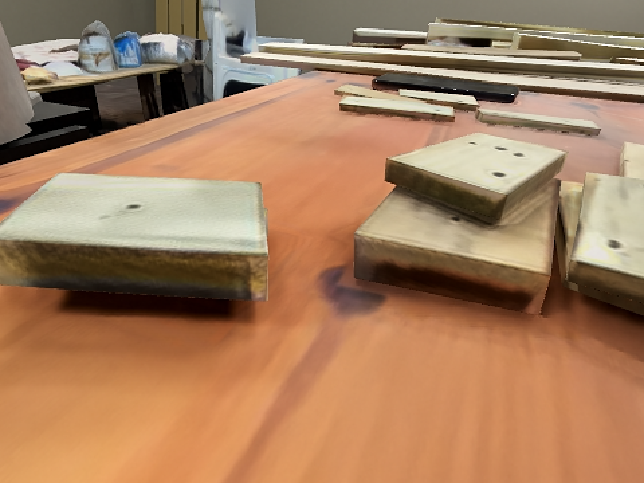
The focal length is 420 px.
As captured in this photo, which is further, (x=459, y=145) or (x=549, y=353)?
(x=459, y=145)

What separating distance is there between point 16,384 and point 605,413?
132 mm

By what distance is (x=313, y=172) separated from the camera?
224 mm

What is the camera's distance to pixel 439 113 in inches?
13.36

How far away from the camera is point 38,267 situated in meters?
0.108

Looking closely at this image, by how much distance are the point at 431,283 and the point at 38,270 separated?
10.6cm

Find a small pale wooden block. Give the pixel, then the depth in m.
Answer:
(94, 212), 0.120 m

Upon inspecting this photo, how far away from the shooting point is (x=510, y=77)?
0.541 meters

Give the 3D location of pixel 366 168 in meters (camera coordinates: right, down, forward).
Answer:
(0.025, -0.041, 0.234)

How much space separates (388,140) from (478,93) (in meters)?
0.201

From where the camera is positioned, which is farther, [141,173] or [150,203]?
[141,173]

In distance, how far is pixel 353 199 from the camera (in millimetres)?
195

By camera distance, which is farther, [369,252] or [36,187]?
[36,187]

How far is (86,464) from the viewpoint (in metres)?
0.081

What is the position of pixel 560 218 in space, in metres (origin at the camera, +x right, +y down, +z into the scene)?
(0.093, -0.009, 0.162)

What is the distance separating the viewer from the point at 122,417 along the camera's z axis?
9.0cm

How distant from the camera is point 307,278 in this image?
13.7 centimetres

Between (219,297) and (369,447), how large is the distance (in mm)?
50
